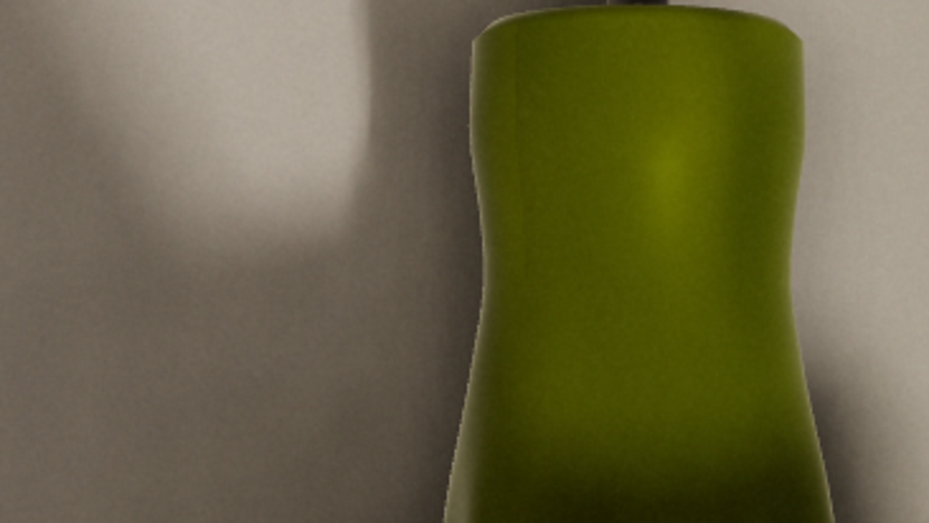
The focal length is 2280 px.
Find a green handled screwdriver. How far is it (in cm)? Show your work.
Location: (661, 255)
Opposite edges: (469, 88), (803, 88)
Apparent span = 803 − 469 = 334 px
Physical span ≈ 1.6 cm
Distance from the camera = focal length × physical span / apparent span = 2280 × 1.6 / 334 = 10.9 cm
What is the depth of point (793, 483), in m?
0.104
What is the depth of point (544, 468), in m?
0.101
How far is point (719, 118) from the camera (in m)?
0.104
